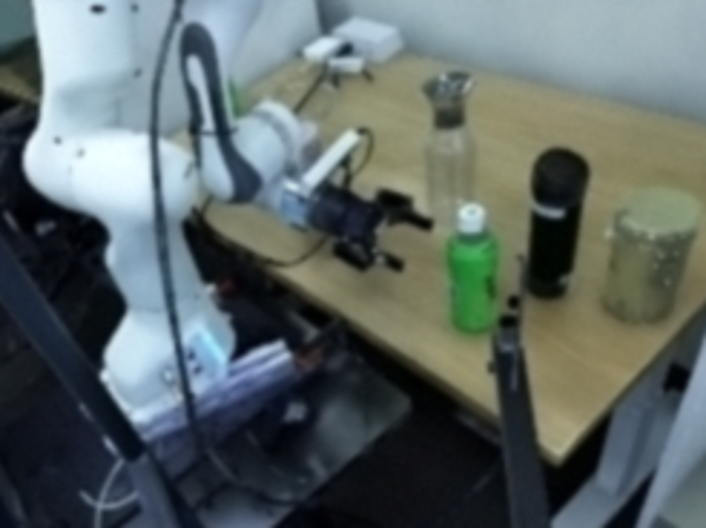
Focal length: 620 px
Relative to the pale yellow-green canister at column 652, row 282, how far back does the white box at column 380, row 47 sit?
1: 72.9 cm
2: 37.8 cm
1
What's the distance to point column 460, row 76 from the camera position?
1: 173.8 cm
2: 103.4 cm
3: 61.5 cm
2
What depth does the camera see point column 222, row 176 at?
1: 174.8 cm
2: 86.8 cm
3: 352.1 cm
2
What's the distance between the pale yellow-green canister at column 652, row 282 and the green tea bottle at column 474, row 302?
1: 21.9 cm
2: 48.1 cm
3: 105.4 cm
1
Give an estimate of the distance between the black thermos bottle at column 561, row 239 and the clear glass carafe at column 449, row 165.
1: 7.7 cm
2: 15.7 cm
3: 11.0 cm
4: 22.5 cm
4
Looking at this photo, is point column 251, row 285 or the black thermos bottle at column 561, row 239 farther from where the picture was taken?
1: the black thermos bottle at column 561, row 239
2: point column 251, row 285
2
